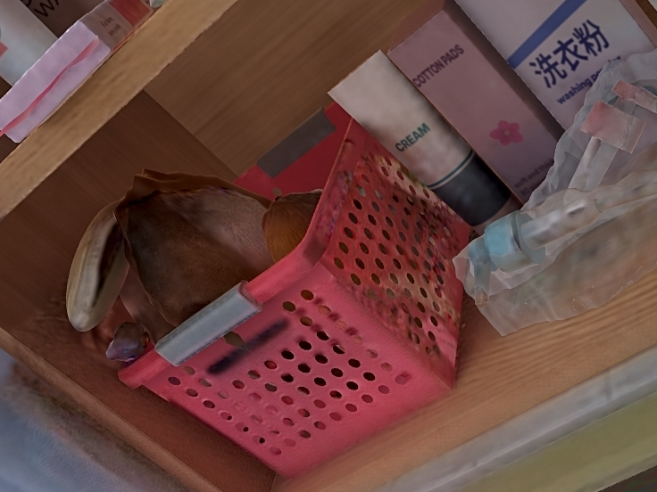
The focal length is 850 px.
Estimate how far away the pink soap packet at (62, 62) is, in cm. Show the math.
Actual size ≈ 2.2 cm
Endpoints: (49, 48), (83, 83)
Apparent size = √((83 - 49)² + (83 - 48)²) = 49 px
Distance from the camera = focal length × actual size / apparent size = 850 × 2.2 / 49 = 38.2 cm
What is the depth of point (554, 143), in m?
0.567
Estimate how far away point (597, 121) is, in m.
0.520
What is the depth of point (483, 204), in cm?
59.7
